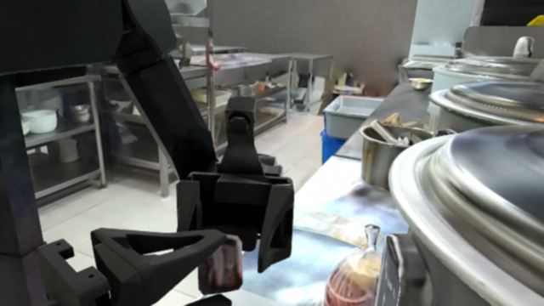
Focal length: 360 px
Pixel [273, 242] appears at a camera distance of 31.6 centimeters.
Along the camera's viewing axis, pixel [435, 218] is 22.7 centimeters out.
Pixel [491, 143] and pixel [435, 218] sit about 12.2 centimeters from each other.
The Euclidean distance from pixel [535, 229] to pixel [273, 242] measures 19.2 centimeters.
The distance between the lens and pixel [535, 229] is 18.5 centimeters.
